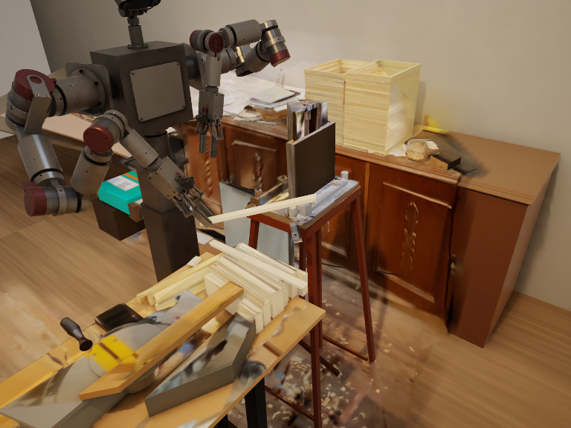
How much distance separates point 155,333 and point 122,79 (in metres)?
0.836

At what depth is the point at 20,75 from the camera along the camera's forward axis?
111.9 centimetres

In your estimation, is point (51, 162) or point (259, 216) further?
point (259, 216)

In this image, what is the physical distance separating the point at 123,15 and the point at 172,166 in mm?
620

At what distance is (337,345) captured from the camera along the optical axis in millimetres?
2068

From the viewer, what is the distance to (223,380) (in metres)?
0.966

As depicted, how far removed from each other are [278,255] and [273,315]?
1304 mm

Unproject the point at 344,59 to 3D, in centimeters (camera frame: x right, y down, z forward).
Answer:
(31.7, -82.7, 228.2)

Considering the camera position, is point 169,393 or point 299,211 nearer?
point 169,393

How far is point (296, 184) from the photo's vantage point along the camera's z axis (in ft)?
4.357

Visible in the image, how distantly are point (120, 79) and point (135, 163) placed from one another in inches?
14.97

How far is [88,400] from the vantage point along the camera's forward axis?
0.872m

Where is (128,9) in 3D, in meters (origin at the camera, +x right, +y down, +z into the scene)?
(-0.503, -0.655, 1.361)

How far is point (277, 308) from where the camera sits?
3.790 feet

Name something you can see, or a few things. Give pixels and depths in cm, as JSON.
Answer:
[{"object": "long light wood strip", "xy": [239, 213], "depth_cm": 118.0}, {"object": "grey miter saw", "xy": [132, 343], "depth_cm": 98.2}]

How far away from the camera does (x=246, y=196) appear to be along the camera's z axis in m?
2.422

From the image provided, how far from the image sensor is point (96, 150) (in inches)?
39.06

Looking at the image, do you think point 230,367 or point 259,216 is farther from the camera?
point 259,216
